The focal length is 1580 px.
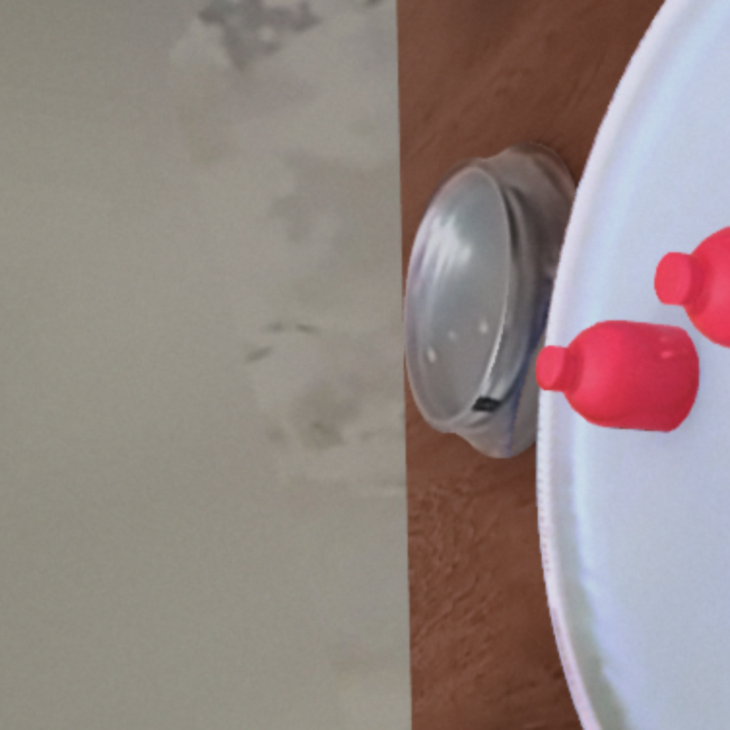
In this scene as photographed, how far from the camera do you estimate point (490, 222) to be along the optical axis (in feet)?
1.68

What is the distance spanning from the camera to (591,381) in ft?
1.29

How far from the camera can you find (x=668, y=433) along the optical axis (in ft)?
1.35

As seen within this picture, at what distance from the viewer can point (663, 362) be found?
0.40 metres

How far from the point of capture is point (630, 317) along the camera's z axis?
1.436ft

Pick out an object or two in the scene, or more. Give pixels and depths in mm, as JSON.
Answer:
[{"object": "small red bottle", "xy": [630, 377], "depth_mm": 392}]

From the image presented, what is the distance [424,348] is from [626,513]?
0.479 feet

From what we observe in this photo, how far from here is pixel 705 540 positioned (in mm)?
391

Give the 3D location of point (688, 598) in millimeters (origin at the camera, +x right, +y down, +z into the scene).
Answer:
(82, 59, 396)

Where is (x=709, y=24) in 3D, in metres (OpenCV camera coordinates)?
(0.089, -0.087, 0.411)

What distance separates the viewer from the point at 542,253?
0.49 m

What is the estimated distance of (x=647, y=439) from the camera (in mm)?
422

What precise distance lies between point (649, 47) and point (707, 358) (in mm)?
86
